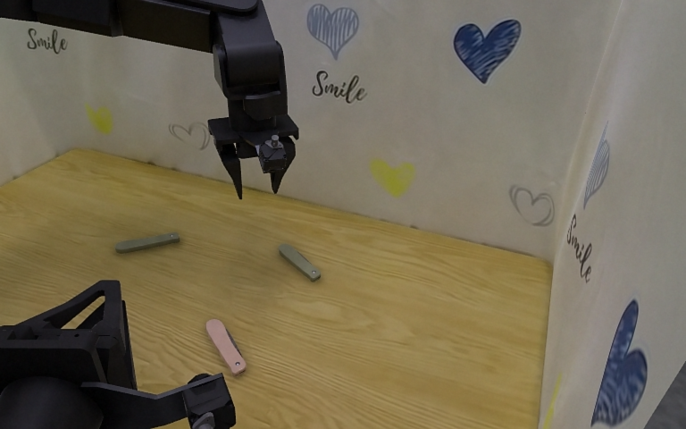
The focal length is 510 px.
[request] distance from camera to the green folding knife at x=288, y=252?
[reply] 83.2 centimeters
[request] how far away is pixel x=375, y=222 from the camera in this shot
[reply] 93.2 centimeters
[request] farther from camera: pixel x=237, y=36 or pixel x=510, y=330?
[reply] pixel x=510, y=330
